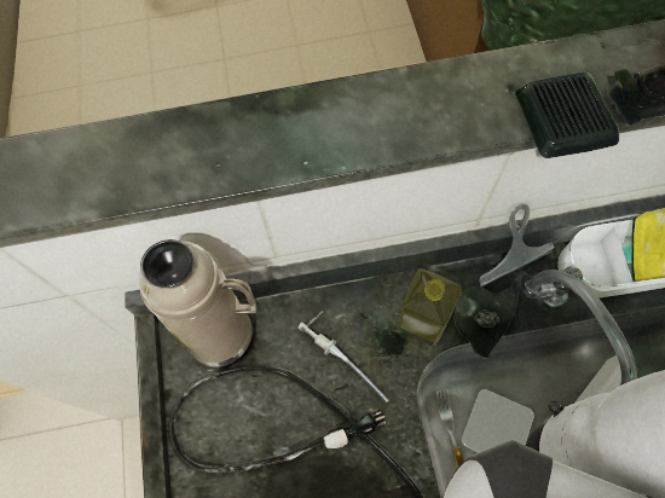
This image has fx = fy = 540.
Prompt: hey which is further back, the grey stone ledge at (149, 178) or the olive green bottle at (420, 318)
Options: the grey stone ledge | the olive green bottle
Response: the olive green bottle

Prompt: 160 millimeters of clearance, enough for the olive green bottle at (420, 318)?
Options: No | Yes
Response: Yes

